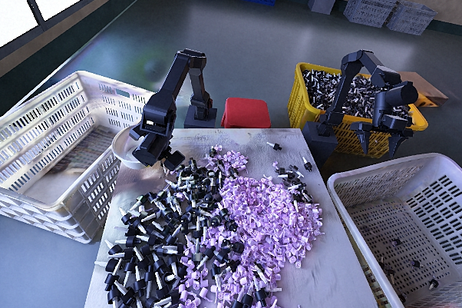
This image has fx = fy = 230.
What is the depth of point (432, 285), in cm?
110.9
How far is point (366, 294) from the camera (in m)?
0.683
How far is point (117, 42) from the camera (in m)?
2.172
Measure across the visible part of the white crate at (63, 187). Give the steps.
Actual size ≈ 68.5 cm
Opposite edges: (16, 219), (72, 73)
Size in pixels = √((72 − 16)² + (219 − 73)²) = 156 px
